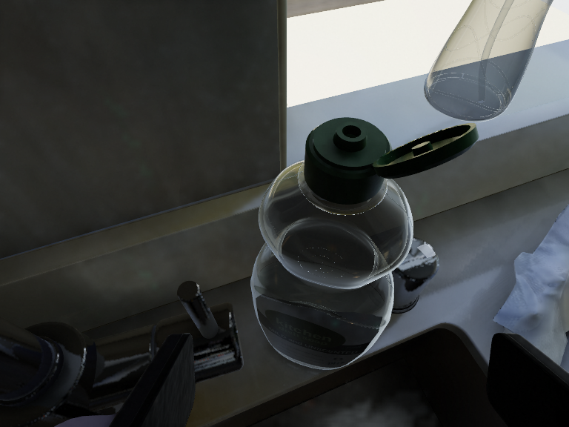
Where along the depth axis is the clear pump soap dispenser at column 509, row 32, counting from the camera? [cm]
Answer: 23.7 centimeters
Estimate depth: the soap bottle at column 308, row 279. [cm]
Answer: 14.8 centimeters
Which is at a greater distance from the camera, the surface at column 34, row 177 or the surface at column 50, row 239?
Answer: the surface at column 50, row 239
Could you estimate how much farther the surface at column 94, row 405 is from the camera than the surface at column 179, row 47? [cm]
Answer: 2.5 centimeters
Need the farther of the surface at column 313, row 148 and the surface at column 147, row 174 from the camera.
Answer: the surface at column 147, row 174
